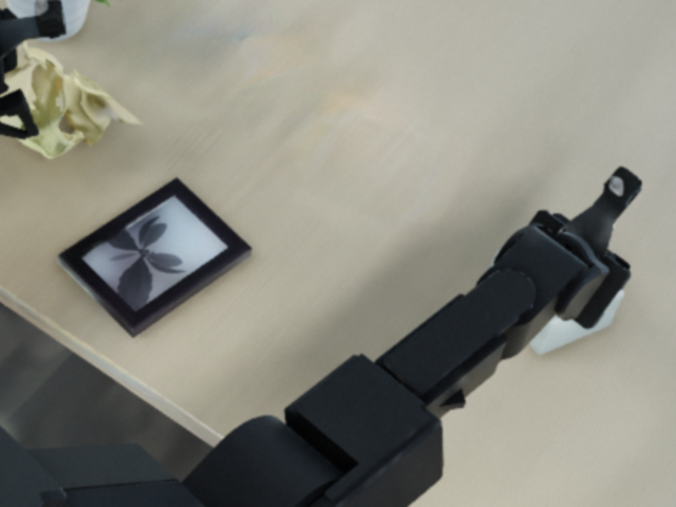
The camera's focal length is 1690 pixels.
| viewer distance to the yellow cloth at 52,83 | 1.7 m |
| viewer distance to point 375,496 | 1.3 m |
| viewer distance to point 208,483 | 1.3 m |
